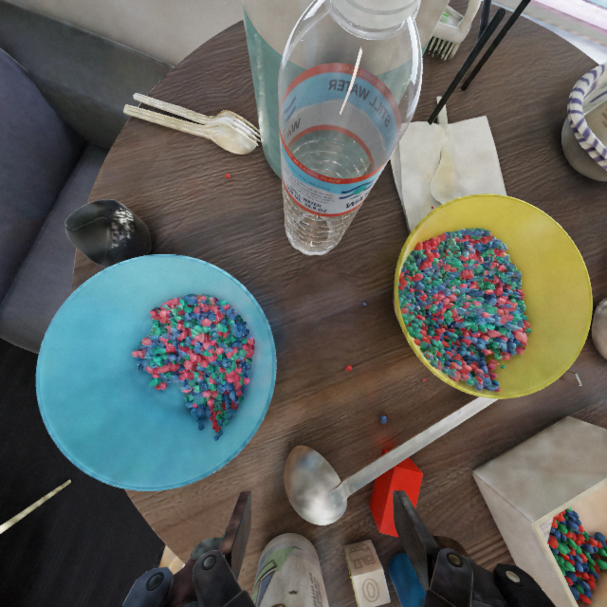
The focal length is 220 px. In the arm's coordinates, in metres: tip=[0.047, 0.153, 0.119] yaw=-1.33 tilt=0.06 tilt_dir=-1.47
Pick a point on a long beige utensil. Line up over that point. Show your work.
Long beige utensil: at (219, 133)
Spot straight below the gripper: (309, 426)
Error right in the picture ≈ -0.102 m
Error up in the picture ≈ 0.320 m
Picture right, in the arm's axes = (cos(yaw), sin(yaw)) = (cos(-1.33), sin(-1.33)) = (0.238, -0.971)
Picture up, in the arm's axes = (-sin(yaw), cos(yaw)) = (0.971, 0.238)
Move = error right * picture right + error up * picture up = -0.102 * (0.238, -0.971) + 0.320 * (0.971, 0.238) = (0.286, 0.175) m
Target = tip + move = (0.047, 0.153) + (0.286, 0.175) = (0.333, 0.328) m
Length of the move = sqrt(0.286^2 + 0.175^2) = 0.335 m
Already lined up (within 0.02 m)? 0.335 >= 0.02, so no
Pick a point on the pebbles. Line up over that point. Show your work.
Pebbles: at (207, 314)
Spot straight below the gripper: (309, 426)
Error right in the picture ≈ -0.102 m
Error up in the picture ≈ 0.119 m
Picture right, in the arm's axes = (cos(yaw), sin(yaw)) = (cos(-1.33), sin(-1.33)) = (0.238, -0.971)
Picture up, in the arm's axes = (-sin(yaw), cos(yaw)) = (0.971, 0.238)
Move = error right * picture right + error up * picture up = -0.102 * (0.238, -0.971) + 0.119 * (0.971, 0.238) = (0.091, 0.127) m
Target = tip + move = (0.047, 0.153) + (0.091, 0.127) = (0.138, 0.280) m
Length of the move = sqrt(0.091^2 + 0.127^2) = 0.156 m
Already lined up (within 0.02 m)? 0.156 >= 0.02, so no
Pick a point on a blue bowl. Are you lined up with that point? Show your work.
Blue bowl: at (95, 372)
Spot straight below the gripper: (309, 426)
Error right in the picture ≈ -0.190 m
Error up in the picture ≈ 0.067 m
Picture right, in the arm's axes = (cos(yaw), sin(yaw)) = (cos(-1.33), sin(-1.33)) = (0.238, -0.971)
Picture up, in the arm's axes = (-sin(yaw), cos(yaw)) = (0.971, 0.238)
Move = error right * picture right + error up * picture up = -0.190 * (0.238, -0.971) + 0.067 * (0.971, 0.238) = (0.020, 0.200) m
Target = tip + move = (0.047, 0.153) + (0.020, 0.200) = (0.067, 0.353) m
Length of the move = sqrt(0.020^2 + 0.200^2) = 0.201 m
Lined up (within 0.02 m)? 0.201 >= 0.02, so no
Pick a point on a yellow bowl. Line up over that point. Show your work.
Yellow bowl: at (557, 255)
Spot straight below the gripper: (309, 426)
Error right in the picture ≈ 0.225 m
Error up in the picture ≈ 0.172 m
Picture right, in the arm's axes = (cos(yaw), sin(yaw)) = (cos(-1.33), sin(-1.33)) = (0.238, -0.971)
Picture up, in the arm's axes = (-sin(yaw), cos(yaw)) = (0.971, 0.238)
Move = error right * picture right + error up * picture up = 0.225 * (0.238, -0.971) + 0.172 * (0.971, 0.238) = (0.221, -0.178) m
Target = tip + move = (0.047, 0.153) + (0.221, -0.178) = (0.268, -0.025) m
Length of the move = sqrt(0.221^2 + (-0.178)^2) = 0.284 m
Already lined up (within 0.02 m)? 0.284 >= 0.02, so no
